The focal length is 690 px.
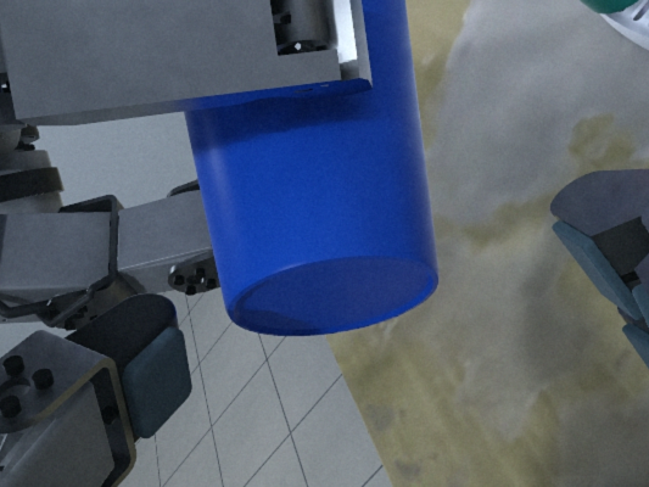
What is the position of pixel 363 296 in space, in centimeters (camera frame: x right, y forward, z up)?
(1.0, 18.5, -1.4)

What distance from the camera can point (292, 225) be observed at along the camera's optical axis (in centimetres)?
16.0

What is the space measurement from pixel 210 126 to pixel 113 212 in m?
0.084

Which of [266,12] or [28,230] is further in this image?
[28,230]

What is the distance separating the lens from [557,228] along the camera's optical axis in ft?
0.495

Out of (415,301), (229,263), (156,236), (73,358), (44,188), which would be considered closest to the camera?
(73,358)

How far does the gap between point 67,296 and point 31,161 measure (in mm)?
211

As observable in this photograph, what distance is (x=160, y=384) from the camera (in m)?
0.155

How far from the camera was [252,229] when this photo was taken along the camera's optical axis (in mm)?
164

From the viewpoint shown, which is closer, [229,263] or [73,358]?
[73,358]

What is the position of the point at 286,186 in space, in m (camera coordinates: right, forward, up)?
(-0.009, 0.163, 0.013)

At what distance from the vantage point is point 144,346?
0.496 ft

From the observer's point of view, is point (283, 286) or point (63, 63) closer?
point (63, 63)

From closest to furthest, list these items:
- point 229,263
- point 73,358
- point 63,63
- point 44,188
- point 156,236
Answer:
point 63,63 < point 73,358 < point 229,263 < point 156,236 < point 44,188

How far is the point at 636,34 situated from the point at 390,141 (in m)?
0.349

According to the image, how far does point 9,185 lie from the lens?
397 mm

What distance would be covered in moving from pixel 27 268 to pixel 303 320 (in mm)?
105

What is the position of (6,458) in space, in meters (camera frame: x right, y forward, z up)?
(-0.057, 0.123, -0.039)

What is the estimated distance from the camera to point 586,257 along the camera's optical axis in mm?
143

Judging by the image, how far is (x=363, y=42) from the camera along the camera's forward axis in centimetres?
14.3

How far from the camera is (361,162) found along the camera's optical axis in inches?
6.52

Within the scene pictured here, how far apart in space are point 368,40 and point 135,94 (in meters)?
0.081
